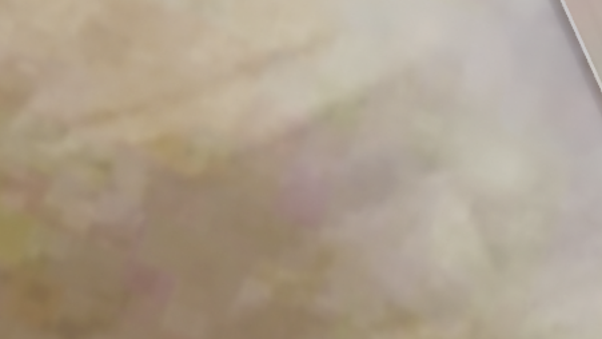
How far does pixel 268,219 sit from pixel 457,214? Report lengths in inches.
4.8 inches.
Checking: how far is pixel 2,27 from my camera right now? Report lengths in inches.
36.3 inches.
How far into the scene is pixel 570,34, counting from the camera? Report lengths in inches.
37.4 inches.
